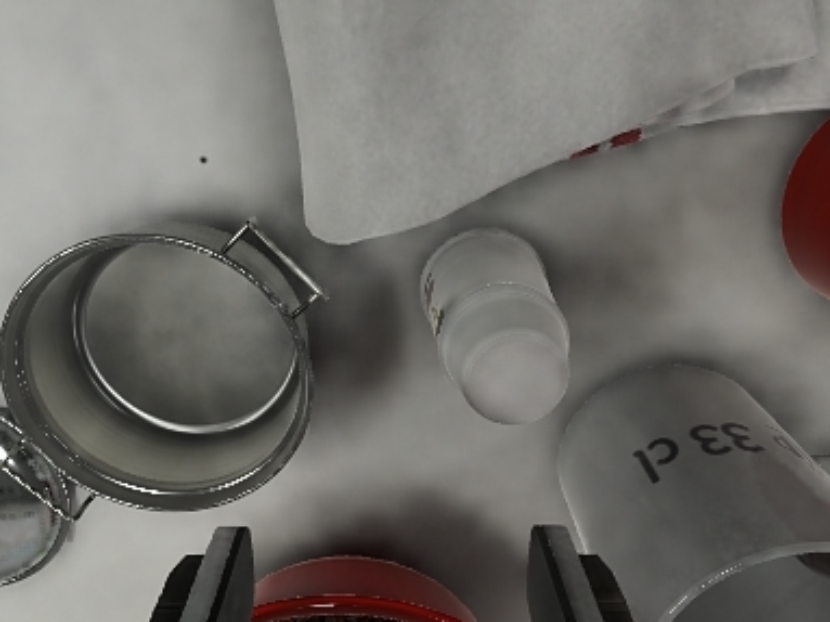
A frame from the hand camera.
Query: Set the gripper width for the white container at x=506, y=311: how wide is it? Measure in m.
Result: 0.04 meters
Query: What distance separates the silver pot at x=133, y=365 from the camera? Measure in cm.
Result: 25 centimeters
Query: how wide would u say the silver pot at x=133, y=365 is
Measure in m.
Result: 0.10 meters
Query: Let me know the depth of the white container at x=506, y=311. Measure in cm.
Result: 18 centimeters
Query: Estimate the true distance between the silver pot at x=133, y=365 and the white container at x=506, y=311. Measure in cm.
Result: 15 centimeters
